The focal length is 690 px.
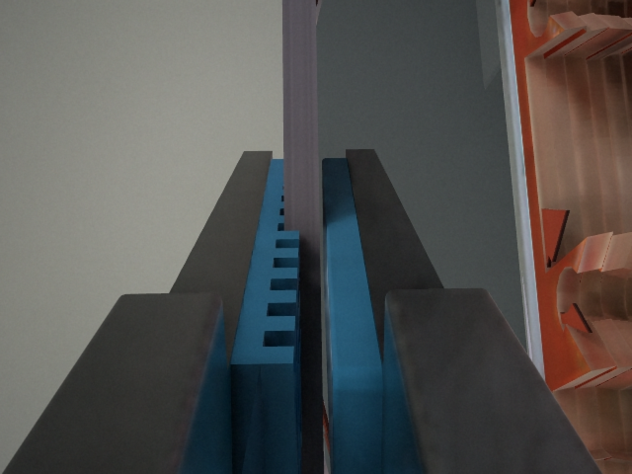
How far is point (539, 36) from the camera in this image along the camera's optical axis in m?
0.424

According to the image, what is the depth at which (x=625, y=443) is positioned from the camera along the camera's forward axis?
41.6 centimetres

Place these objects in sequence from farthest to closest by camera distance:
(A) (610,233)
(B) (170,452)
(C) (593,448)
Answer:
(C) (593,448) → (A) (610,233) → (B) (170,452)

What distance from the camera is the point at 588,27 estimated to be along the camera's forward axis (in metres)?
0.385

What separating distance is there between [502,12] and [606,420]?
28.0 cm

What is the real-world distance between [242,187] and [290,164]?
0.011m

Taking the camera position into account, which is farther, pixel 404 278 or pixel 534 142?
pixel 534 142

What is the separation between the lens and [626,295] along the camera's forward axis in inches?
16.06

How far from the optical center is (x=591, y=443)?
16.48 inches

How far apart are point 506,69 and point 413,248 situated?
45.9 centimetres

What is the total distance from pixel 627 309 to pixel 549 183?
8.9 centimetres

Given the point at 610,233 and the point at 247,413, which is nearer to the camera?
the point at 247,413

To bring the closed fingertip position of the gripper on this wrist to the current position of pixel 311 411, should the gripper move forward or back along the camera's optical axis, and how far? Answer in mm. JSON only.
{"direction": "back", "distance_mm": 29}

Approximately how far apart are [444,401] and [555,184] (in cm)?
43.1

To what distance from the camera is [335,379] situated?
42 mm

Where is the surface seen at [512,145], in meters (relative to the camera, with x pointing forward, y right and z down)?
(0.478, 0.135, -0.063)

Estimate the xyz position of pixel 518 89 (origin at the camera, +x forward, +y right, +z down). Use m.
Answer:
(0.458, 0.134, -0.097)

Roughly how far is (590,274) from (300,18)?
0.376 metres

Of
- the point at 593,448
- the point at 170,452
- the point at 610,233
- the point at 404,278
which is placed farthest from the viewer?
the point at 593,448

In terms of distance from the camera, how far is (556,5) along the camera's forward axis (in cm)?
43.6

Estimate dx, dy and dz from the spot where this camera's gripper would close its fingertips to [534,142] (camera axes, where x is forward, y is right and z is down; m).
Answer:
(0.347, 0.138, -0.057)

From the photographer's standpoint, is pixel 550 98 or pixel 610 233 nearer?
pixel 610 233

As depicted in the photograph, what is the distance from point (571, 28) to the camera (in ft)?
1.243

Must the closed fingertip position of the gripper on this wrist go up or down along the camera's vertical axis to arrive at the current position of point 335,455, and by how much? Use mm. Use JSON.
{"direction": "down", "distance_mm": 16}

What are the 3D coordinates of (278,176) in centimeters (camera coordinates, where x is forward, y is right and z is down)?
(7.8, -0.4, -0.7)

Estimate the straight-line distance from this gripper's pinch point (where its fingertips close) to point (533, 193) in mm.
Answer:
377

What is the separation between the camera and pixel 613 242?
1.201 ft
